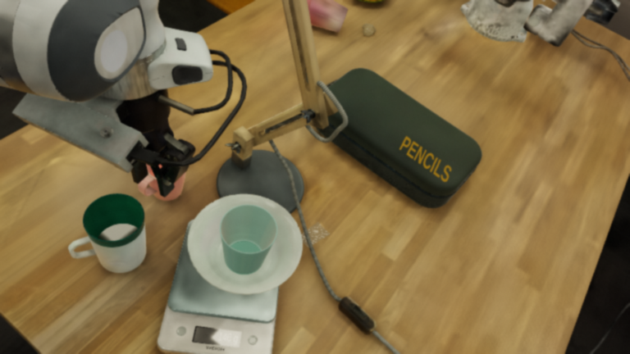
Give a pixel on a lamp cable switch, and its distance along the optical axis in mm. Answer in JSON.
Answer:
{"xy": [348, 304], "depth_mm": 713}

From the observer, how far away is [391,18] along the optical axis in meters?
1.23

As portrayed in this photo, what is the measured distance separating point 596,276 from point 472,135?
1118mm

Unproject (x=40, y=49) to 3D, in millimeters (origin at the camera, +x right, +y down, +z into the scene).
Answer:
(-193, -90, 342)

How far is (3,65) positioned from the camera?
354 millimetres

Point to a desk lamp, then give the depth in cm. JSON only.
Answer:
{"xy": [234, 180], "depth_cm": 81.6}

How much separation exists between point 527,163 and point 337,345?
0.57 m

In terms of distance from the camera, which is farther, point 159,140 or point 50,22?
point 159,140

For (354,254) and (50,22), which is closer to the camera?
(50,22)

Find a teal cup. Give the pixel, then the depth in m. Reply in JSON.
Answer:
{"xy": [241, 234], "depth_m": 0.714}

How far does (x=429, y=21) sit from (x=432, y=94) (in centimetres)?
28.3

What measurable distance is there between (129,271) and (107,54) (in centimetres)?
41.0

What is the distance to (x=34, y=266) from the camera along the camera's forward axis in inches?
26.58

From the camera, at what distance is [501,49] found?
1.24m

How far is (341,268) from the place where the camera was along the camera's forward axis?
2.516 ft

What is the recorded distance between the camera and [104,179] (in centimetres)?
78.1

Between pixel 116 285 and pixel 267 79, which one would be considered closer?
pixel 116 285

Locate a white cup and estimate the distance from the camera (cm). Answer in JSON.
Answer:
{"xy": [102, 226], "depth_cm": 68.9}

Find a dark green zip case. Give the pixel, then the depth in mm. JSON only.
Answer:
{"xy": [415, 134], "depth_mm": 876}

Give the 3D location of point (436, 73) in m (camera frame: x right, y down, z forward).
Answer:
(0.282, -0.240, 1.123)

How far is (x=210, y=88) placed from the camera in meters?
0.95

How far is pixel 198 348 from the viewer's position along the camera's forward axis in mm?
634
